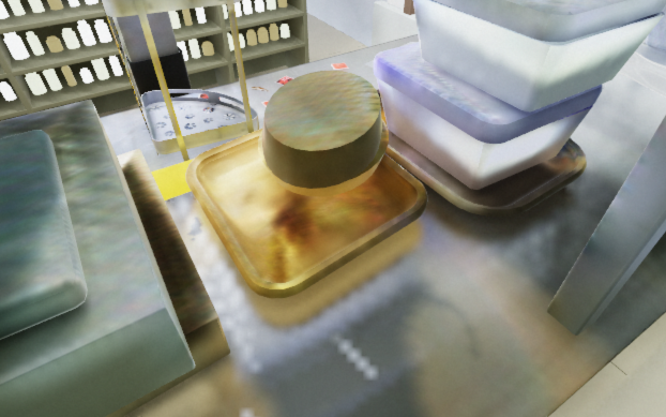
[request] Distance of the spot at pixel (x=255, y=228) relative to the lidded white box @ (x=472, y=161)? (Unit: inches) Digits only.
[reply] 7.6
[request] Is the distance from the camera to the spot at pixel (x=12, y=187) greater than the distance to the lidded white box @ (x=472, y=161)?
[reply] No
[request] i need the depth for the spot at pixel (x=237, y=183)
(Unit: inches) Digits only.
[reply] 15.2
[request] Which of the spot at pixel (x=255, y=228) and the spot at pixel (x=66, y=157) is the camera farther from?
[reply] spot at pixel (x=255, y=228)
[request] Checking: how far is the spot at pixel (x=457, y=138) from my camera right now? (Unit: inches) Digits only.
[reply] 13.9
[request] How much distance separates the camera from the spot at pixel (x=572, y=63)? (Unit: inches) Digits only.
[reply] 11.6
